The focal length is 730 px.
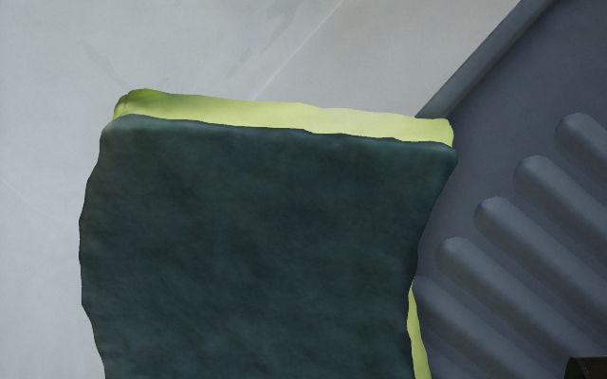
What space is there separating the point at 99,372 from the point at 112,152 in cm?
19.5

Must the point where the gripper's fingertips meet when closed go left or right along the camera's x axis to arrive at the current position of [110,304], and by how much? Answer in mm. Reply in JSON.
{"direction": "left", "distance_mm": 34}

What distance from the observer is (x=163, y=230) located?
141mm

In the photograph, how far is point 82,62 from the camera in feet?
1.220

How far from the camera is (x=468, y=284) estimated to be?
0.173 m

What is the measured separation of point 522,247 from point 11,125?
29.8 centimetres

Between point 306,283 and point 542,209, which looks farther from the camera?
point 542,209

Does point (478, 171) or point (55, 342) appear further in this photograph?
point (55, 342)

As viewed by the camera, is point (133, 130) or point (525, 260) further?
point (525, 260)

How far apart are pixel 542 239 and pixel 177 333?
0.281ft

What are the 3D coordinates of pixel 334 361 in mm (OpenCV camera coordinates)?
(6, 35, 150)

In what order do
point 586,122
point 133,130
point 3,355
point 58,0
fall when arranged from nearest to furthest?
1. point 133,130
2. point 586,122
3. point 3,355
4. point 58,0

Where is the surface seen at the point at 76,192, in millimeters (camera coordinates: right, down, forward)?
(-122, 2, 391)

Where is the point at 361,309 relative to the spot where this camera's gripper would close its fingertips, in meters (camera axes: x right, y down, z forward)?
(0.016, -0.003, 0.024)

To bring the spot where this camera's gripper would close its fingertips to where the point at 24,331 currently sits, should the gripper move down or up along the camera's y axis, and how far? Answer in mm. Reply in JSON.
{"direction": "down", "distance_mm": 37}

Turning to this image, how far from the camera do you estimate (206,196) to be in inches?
5.45

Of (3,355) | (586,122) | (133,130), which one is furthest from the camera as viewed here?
(3,355)

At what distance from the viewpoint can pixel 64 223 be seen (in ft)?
1.272

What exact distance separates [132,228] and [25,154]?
0.272m

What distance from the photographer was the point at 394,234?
0.142 meters

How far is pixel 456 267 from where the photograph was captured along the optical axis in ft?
0.560

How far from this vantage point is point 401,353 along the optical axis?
150 millimetres

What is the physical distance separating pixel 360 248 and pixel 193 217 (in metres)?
0.033

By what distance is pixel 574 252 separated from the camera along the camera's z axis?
0.172 m

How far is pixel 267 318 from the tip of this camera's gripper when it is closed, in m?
0.025

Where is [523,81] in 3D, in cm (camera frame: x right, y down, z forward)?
(4.8, -2.4, 16.0)
